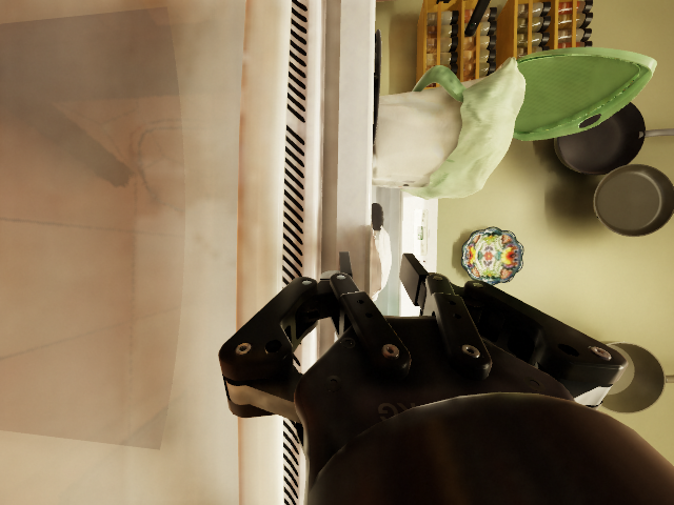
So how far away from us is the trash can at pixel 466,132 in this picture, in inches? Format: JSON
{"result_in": 13.8}
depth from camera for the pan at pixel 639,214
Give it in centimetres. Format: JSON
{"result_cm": 74.2}
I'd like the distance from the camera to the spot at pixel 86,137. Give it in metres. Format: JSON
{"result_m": 0.246}
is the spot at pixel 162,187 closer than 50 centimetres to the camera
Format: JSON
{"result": true}
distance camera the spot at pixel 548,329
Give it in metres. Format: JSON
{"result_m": 0.089}
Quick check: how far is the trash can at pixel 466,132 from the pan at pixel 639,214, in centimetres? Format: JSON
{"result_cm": 87.1}
